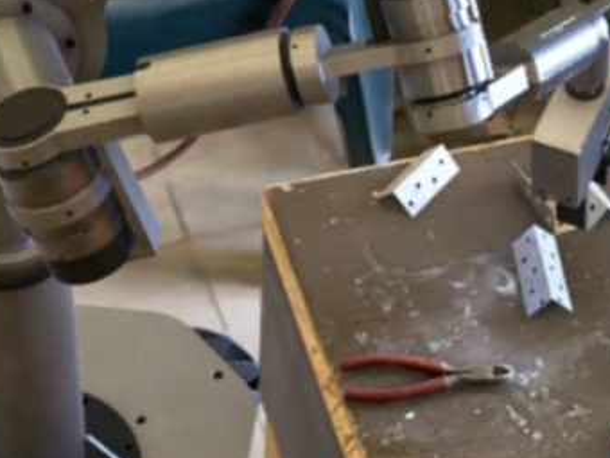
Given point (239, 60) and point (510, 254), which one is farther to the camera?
point (510, 254)

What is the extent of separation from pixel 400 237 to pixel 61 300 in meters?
0.41

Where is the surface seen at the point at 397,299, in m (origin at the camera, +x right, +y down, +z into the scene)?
(0.085, 0.064, 2.419)

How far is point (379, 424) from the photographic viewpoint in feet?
7.59

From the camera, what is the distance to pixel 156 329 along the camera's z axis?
310.7 cm

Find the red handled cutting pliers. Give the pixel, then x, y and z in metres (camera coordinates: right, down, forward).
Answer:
[431, 387], at (0.112, 0.140, 2.329)

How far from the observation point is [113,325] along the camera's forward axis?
311.1 centimetres

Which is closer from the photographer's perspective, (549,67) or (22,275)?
(549,67)

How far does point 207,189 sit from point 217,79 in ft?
5.90

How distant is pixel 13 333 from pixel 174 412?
37.6cm

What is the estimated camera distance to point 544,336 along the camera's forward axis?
93.98 inches

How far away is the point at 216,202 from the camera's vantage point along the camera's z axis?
3708 mm

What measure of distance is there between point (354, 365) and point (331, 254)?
0.15m

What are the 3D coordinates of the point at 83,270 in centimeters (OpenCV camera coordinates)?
(-17.2, 3.2, 205.0)

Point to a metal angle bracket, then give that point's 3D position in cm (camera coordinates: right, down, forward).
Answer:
(427, 166), at (11.7, -6.0, 251.5)

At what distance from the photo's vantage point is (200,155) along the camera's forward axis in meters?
3.77

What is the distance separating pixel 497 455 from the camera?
7.514 ft

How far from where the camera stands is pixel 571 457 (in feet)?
7.51
